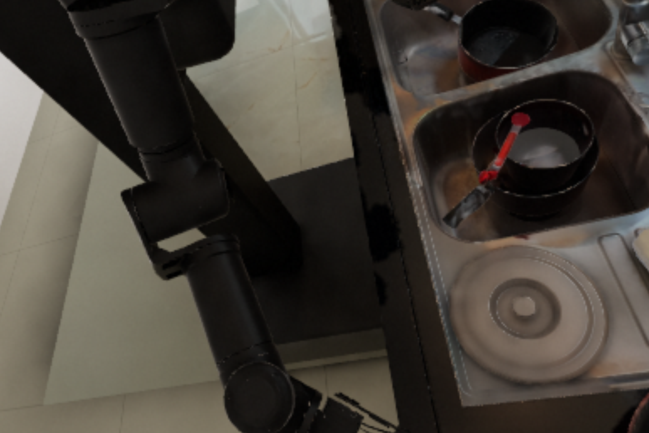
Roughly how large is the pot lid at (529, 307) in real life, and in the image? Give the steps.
True span ~ 18.6 cm
Edges: (529, 247), (529, 384)
Apparent span = 384 - 247 = 137 px
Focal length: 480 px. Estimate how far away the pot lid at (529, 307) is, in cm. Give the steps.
Depth = focal length * true span / apparent span = 480 * 18.6 / 137 = 65.2 cm
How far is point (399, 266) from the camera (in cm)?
71.0
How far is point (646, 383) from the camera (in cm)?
55.7
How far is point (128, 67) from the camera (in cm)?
51.0
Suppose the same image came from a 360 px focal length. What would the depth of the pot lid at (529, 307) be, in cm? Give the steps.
Depth = focal length * true span / apparent span = 360 * 18.6 / 137 = 48.9 cm
